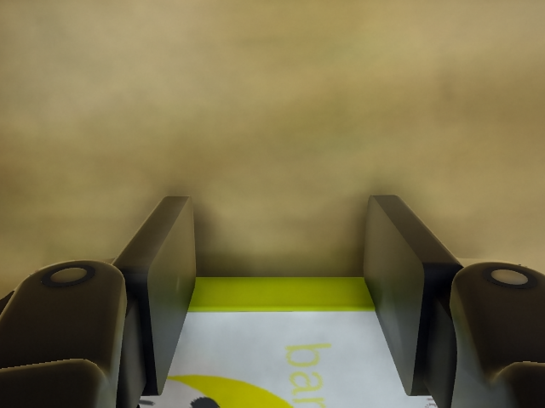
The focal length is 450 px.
[request] Which one is farther, camera-wise: the point at x=275, y=189 or the point at x=134, y=291?
[reply] point at x=275, y=189
[request] Let me know the depth of the point at x=154, y=291. Answer in cm. Just the number.
[reply] 6.5
[request] Under 5 cm from the camera, the point at x=299, y=243? Reply YES or NO.
[reply] NO
[request] How far away does the point at x=34, y=180 sit from the point where this was shot? Answer in cm. Just the number.
[reply] 9.9
[request] Calculate the distance from the point at x=134, y=291 to the point at x=275, y=189. Answer in cm. Just the number.
[reply] 4.5
